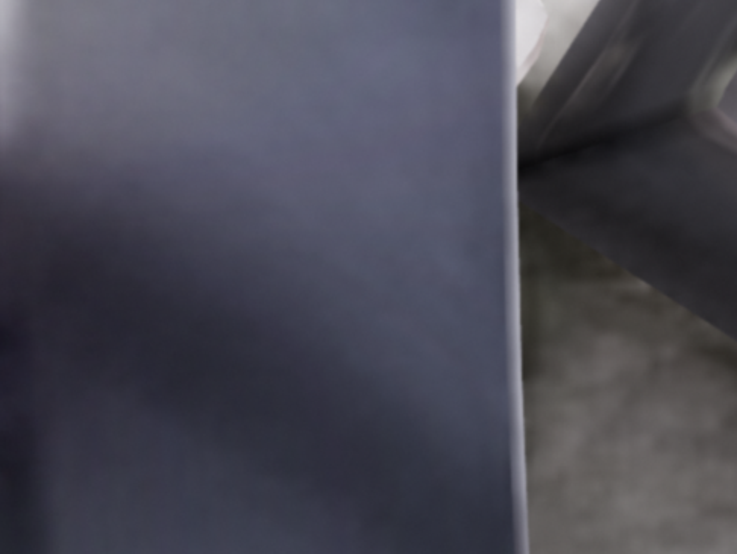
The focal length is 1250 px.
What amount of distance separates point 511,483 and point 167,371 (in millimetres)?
32

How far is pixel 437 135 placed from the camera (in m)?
0.107

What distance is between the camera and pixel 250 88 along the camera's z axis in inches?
4.17

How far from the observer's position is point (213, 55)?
4.16 inches

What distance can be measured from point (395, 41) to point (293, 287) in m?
0.022

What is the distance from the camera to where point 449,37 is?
10.7cm

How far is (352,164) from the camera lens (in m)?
0.107

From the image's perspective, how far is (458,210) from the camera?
107 millimetres

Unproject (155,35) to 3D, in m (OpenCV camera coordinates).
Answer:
(-0.018, -0.020, 0.105)

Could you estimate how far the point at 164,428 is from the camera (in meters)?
0.106

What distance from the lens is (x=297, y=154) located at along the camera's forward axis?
0.106 meters

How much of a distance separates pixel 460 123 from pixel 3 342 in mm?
43

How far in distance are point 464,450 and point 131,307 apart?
0.031 meters

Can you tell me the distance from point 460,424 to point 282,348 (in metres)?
0.017

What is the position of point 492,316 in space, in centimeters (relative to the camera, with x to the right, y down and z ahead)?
(1.1, 0.3, 10.9)

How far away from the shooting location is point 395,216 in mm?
107

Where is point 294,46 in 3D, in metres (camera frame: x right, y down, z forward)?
(-0.006, -0.019, 0.106)
